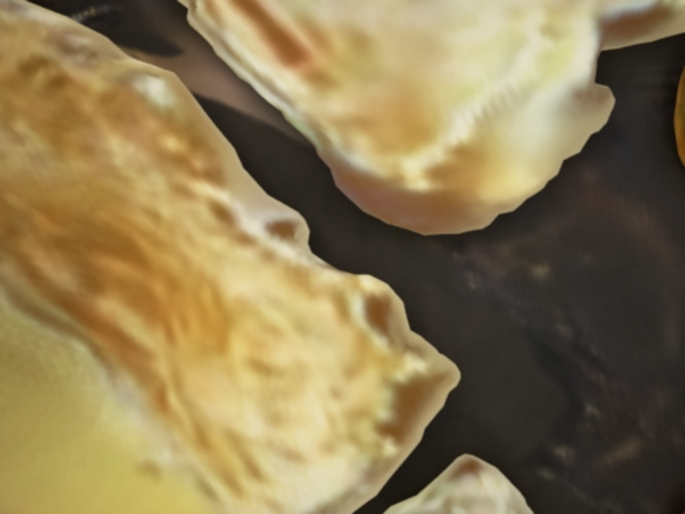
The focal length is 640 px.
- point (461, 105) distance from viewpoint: 16.8 cm
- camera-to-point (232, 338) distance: 16.2 cm
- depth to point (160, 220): 16.1 cm
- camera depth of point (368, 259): 19.2 cm
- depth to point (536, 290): 19.2 cm
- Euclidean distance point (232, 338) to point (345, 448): 4.0 cm
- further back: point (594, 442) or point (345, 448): point (594, 442)
